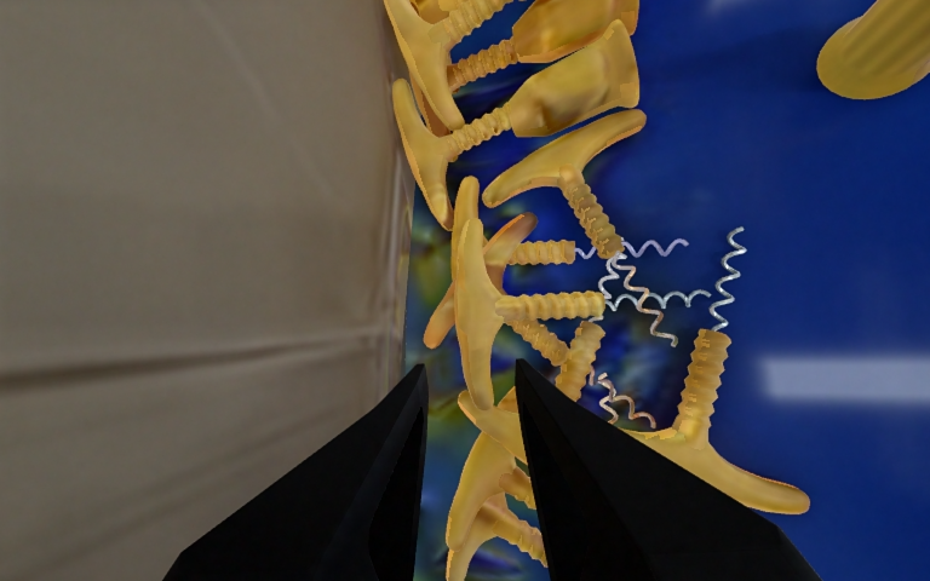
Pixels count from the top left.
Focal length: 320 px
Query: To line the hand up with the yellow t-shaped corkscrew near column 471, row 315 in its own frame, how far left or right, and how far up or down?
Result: Right: 0.1 centimeters; up: 1.0 centimeters
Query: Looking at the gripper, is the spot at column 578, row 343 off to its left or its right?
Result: Right
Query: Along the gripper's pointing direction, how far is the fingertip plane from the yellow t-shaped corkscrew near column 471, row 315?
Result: About 2.4 centimeters
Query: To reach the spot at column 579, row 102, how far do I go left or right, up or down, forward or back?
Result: Right: 5.0 centimeters; up: 9.0 centimeters; forward: 7.4 centimeters
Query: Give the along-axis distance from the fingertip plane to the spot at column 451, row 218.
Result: About 8.5 centimeters
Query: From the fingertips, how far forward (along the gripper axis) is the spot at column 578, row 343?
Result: About 2.1 centimeters
